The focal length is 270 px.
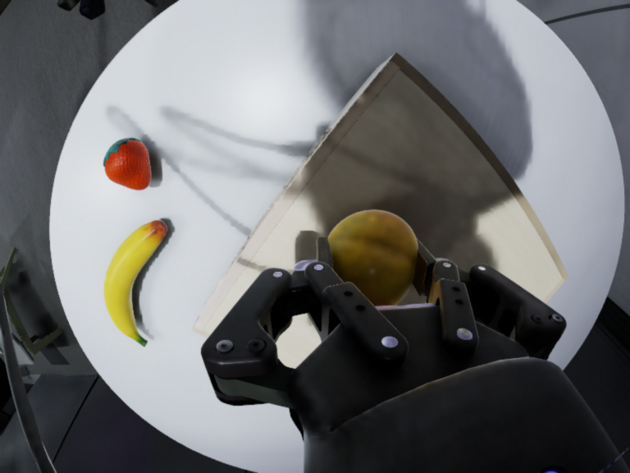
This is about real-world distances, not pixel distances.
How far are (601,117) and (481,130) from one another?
227 millimetres

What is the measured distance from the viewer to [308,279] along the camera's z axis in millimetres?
119

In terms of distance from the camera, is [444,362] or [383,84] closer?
[444,362]

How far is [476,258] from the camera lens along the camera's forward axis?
8.05 inches

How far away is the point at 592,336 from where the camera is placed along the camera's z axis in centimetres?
60.8

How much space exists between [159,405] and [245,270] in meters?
0.411

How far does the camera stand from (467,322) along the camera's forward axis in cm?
7.9

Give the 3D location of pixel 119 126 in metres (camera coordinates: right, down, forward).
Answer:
(-0.190, -0.106, 0.204)

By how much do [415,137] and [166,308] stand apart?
312 mm

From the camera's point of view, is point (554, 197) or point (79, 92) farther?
point (79, 92)

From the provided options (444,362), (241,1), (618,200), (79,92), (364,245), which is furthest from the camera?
(79,92)

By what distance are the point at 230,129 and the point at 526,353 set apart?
0.242 m

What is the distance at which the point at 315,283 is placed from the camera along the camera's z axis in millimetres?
113

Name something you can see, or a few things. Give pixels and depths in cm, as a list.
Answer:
- yellow banana (124, 266): 22.6 cm
- red strawberry (127, 170): 18.5 cm

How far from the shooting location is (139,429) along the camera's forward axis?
0.959 metres

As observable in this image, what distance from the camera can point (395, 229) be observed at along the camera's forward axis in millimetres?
140

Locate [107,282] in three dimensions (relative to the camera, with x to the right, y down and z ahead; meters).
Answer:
(-0.221, 0.049, 0.232)

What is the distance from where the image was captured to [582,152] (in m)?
0.213
